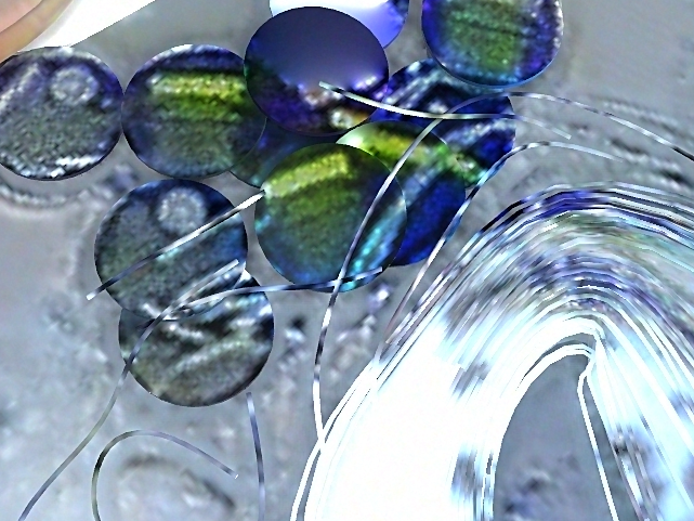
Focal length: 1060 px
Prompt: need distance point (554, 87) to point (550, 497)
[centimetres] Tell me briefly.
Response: A straight line from point (554, 87) to point (550, 497) would be 9.4 centimeters long.

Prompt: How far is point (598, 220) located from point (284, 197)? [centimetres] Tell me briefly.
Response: As the crow flies, point (598, 220) to point (284, 197) is 6.8 centimeters.

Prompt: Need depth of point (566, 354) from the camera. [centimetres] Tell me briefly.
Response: The estimated depth of point (566, 354) from the camera is 22.6 centimeters.

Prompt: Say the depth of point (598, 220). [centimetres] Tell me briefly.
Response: Looking through the camera, point (598, 220) is about 22.8 centimeters away.

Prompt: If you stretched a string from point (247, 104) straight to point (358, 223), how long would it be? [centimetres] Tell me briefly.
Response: The distance from point (247, 104) to point (358, 223) is 3.8 centimeters.

